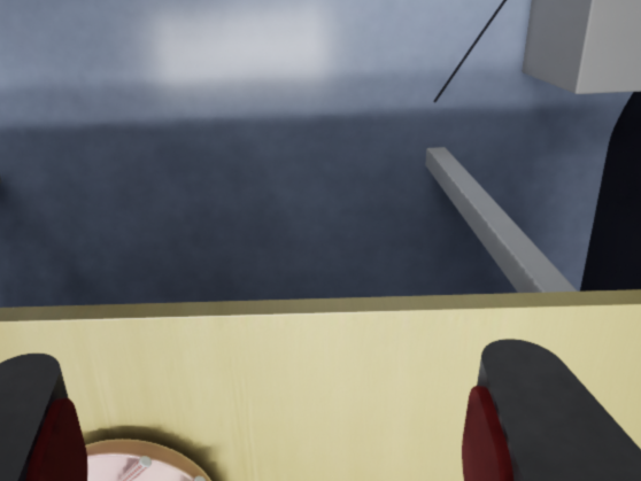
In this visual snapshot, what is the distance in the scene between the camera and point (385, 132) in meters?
1.158

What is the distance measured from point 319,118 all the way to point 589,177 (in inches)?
25.31

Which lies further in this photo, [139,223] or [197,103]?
[139,223]

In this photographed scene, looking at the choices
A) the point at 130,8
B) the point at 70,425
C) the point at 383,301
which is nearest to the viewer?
the point at 70,425

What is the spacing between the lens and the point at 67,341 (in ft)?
1.623

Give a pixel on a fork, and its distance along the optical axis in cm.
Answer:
(139, 467), 51.2 cm

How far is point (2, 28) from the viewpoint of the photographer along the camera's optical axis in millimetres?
1005

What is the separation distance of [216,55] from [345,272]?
61.1cm

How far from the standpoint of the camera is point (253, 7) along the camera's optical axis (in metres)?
1.018

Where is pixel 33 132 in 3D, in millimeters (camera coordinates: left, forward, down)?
(652, 1110, -245)

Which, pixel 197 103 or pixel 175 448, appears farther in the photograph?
pixel 197 103

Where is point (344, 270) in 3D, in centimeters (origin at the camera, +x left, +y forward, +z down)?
(-5.7, 131.9, 7.4)

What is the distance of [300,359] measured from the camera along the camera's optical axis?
0.518 meters

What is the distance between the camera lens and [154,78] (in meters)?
1.072

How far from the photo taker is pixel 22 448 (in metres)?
0.104

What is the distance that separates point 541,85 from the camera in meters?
1.129

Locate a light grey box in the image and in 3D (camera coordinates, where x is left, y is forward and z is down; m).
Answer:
(638,17), at (-0.515, 0.856, -0.364)

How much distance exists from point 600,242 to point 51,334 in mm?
1211

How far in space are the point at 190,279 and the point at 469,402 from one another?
123.6cm
